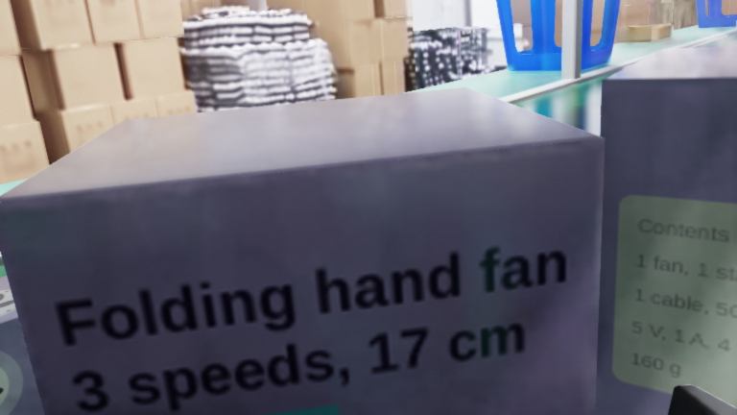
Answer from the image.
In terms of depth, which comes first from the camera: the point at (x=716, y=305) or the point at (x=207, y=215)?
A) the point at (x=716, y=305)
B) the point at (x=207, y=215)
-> B)
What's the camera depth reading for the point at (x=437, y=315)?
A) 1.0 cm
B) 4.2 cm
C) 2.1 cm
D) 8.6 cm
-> D)
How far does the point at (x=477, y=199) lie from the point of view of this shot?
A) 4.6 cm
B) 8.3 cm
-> B)
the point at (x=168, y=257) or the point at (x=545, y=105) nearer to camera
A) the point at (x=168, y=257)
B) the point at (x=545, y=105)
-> A)
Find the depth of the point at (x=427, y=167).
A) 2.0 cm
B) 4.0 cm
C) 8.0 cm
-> C)
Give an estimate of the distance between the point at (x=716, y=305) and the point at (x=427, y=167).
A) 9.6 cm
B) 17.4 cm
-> A)
